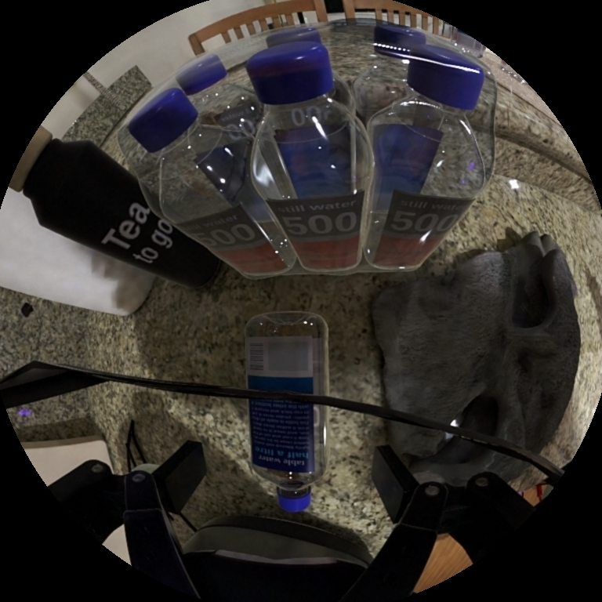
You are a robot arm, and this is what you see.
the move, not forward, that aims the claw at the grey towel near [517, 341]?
20.0 centimeters to the right; 4.9 centimeters up
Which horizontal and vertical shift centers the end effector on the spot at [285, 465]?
0.4 centimeters to the left; 3.0 centimeters down
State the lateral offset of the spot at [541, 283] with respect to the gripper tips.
26.9 centimeters to the right
